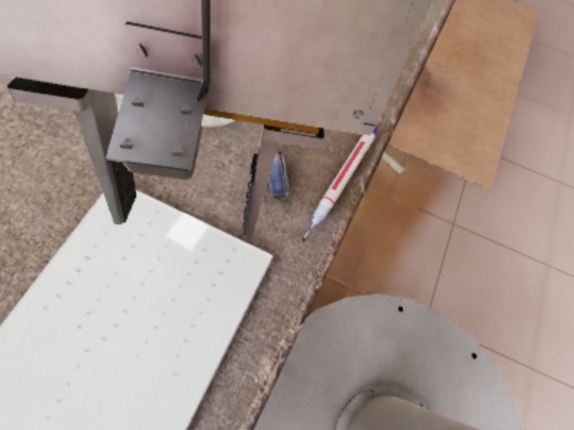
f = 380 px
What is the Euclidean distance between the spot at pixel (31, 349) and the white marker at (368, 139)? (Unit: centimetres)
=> 28.9 cm.
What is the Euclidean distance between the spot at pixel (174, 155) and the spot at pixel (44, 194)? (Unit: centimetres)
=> 23.7 cm.
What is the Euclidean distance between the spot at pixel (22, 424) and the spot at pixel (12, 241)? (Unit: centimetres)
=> 12.3 cm.
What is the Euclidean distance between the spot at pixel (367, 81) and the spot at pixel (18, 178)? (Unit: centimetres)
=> 30.1 cm.
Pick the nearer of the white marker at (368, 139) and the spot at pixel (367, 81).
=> The spot at pixel (367, 81).
